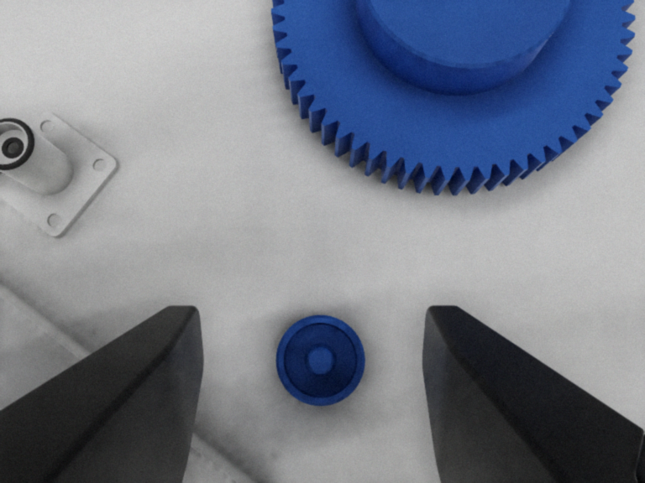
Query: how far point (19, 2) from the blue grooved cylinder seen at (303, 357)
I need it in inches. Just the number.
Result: 3.4
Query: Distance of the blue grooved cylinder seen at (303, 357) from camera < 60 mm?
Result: No.
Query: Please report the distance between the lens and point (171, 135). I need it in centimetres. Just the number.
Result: 11.0
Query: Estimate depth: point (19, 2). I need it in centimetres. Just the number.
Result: 11.5
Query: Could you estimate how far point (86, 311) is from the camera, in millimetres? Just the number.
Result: 105
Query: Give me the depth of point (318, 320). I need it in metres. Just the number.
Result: 0.089
